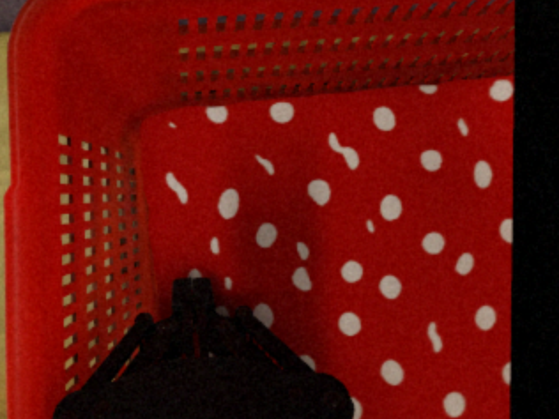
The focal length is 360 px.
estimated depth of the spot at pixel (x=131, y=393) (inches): 4.3
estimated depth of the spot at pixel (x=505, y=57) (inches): 7.9
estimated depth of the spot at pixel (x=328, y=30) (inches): 5.8
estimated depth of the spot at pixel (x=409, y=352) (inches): 7.7
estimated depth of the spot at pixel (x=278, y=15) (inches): 8.7
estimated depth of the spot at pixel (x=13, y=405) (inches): 3.6
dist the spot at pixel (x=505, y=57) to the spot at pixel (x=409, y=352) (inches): 5.8
